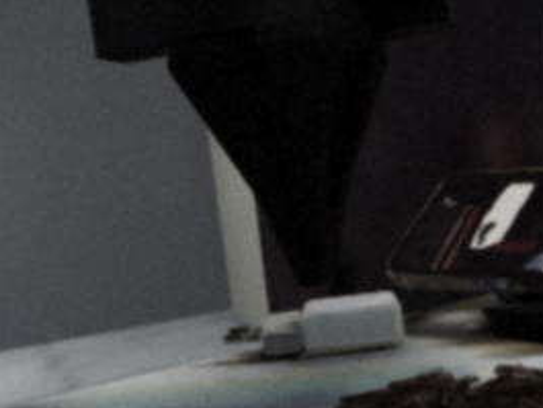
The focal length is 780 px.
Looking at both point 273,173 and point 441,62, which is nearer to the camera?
point 273,173

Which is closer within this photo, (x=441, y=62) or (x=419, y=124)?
(x=441, y=62)

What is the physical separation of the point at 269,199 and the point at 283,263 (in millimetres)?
972

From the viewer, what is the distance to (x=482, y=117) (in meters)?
0.58

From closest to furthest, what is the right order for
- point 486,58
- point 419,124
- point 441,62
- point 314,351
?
point 314,351 → point 486,58 → point 441,62 → point 419,124

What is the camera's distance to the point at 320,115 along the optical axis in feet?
0.69

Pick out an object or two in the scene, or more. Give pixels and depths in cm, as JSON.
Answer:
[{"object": "white charger plug", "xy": [351, 324], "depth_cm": 33.1}]

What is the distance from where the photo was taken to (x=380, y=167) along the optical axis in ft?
2.58

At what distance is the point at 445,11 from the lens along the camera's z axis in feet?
0.77

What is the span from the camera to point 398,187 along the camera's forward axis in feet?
2.46

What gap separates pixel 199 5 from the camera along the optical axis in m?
0.22

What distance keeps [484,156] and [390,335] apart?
297 millimetres

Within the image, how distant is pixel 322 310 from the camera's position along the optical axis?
33.5cm

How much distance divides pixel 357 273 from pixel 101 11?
2.275 ft

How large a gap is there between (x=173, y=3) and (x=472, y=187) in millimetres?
209

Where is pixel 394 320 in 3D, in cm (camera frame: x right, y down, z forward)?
(5.3, 5.0, 32.9)

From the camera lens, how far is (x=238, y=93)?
0.21 meters

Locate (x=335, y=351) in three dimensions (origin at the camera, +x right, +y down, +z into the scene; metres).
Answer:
(0.028, 0.064, 0.333)
